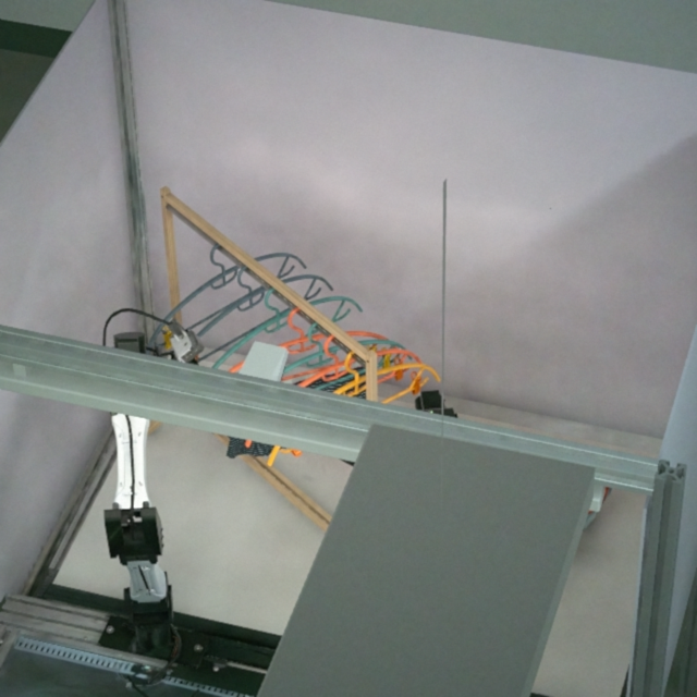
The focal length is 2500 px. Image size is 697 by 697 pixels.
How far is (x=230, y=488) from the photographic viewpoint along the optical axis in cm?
497.7

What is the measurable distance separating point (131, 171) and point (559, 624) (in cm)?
122.8

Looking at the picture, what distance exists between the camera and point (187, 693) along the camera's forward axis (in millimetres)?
4597

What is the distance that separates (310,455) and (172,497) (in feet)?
0.966

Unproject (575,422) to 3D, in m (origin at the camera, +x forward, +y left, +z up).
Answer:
(5.096, -0.462, -0.150)

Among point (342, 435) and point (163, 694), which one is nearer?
point (342, 435)

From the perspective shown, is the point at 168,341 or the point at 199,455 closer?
the point at 168,341

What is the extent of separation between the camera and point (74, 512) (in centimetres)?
500.6

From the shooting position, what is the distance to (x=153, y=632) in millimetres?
4617

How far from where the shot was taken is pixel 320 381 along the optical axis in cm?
464.0

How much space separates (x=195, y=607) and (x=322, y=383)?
19.76 inches

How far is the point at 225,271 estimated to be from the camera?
4.699 metres

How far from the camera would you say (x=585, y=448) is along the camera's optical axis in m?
3.657

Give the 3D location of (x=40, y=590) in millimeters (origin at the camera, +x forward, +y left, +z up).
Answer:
(4805, 591, -465)

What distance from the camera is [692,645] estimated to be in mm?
5428

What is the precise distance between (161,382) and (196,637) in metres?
0.998

